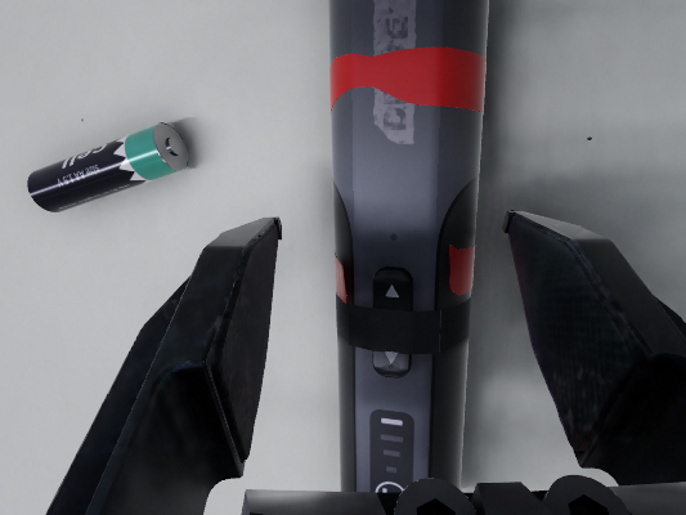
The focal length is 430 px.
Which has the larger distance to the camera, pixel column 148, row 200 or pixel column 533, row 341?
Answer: Pixel column 148, row 200.
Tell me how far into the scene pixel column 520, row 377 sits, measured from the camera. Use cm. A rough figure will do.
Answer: 12 centimeters.
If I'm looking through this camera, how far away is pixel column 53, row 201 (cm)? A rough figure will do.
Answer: 14 centimeters.
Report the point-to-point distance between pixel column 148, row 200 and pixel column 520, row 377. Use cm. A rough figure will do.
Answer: 13 centimeters.
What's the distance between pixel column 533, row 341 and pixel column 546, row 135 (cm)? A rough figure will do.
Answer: 5 centimeters.
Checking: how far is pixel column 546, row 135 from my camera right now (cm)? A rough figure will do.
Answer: 11 centimeters.
